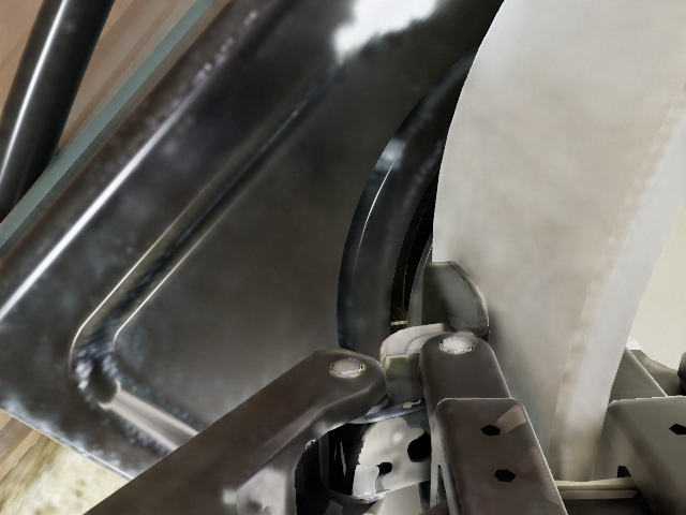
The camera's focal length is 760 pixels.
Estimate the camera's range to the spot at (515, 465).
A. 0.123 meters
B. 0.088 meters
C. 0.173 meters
B.
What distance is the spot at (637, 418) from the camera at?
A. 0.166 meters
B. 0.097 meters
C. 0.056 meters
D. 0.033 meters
B.
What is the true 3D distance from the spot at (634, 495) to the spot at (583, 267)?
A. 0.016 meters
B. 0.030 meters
B.
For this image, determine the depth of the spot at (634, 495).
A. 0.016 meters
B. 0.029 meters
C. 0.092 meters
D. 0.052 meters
C.
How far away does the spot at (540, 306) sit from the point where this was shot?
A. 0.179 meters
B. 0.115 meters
B.
